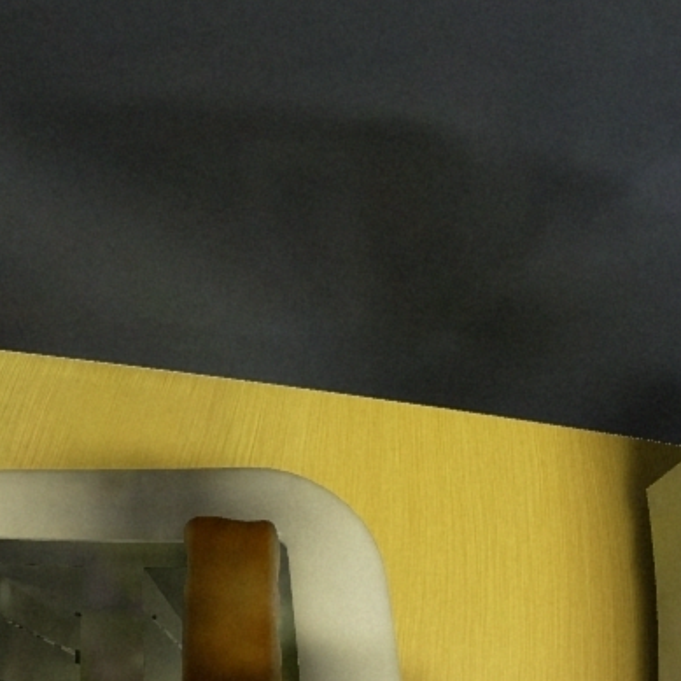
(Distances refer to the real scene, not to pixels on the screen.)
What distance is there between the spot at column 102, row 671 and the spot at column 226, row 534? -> ~4.7 centimetres
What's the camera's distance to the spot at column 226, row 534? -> ~8.9 centimetres
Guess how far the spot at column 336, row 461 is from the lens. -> ~31.7 centimetres
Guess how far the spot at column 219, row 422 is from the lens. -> ~32.4 centimetres
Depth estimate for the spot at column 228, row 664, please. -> ~7.4 centimetres
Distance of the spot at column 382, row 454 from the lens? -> ~32.4 centimetres
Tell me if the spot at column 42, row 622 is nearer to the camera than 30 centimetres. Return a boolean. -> true
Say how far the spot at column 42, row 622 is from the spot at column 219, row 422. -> ~19.1 centimetres
